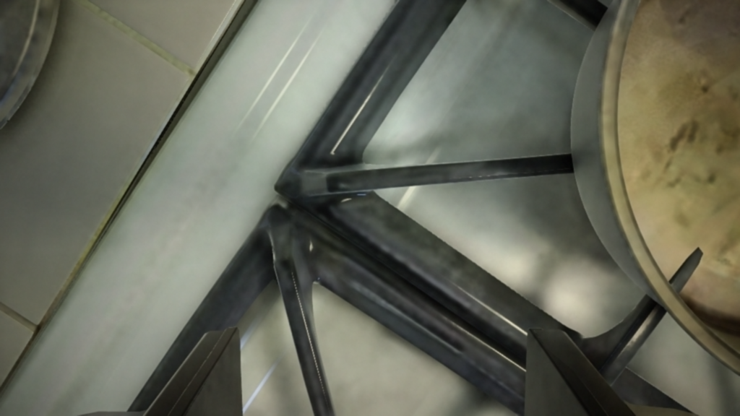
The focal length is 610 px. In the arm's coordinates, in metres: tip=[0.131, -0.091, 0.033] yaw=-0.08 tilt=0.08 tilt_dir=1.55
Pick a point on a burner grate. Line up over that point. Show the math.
Burner grate: at (368, 284)
Going straight down, the gripper lands at: (379, 267)
Error right in the picture: about -0.005 m
Error up in the picture: about -0.006 m
Picture right, in the arm's axes = (cos(yaw), sin(yaw)) = (cos(-0.08), sin(-0.08)) = (0.997, -0.080)
Picture up, in the arm's axes = (-sin(yaw), cos(yaw)) = (0.080, 0.997)
Move = error right * picture right + error up * picture up = -0.005 * (0.997, -0.080) + (-0.006) * (0.080, 0.997) = (-0.005, -0.006) m
Goal = tip + move = (0.131, -0.091) + (-0.005, -0.006) = (0.126, -0.097) m
Distance to move = sqrt((-0.005)^2 + (-0.006)^2) = 0.008 m
Already lined up (within 0.02 m)? 0.008 < 0.02, so yes
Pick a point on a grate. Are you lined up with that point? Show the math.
Grate: at (391, 53)
Going straight down, the gripper lands at: (379, 267)
Error right in the picture: about 0.005 m
Error up in the picture: about 0.080 m
Picture right, in the arm's axes = (cos(yaw), sin(yaw)) = (cos(-0.08), sin(-0.08)) = (0.997, -0.080)
Picture up, in the arm's axes = (-sin(yaw), cos(yaw)) = (0.080, 0.997)
Move = error right * picture right + error up * picture up = 0.005 * (0.997, -0.080) + 0.080 * (0.080, 0.997) = (0.011, 0.079) m
Goal = tip + move = (0.131, -0.091) + (0.011, 0.079) = (0.142, -0.012) m
Distance to move = sqrt(0.011^2 + 0.079^2) = 0.080 m
Lined up (within 0.02 m)? 0.080 >= 0.02, so no
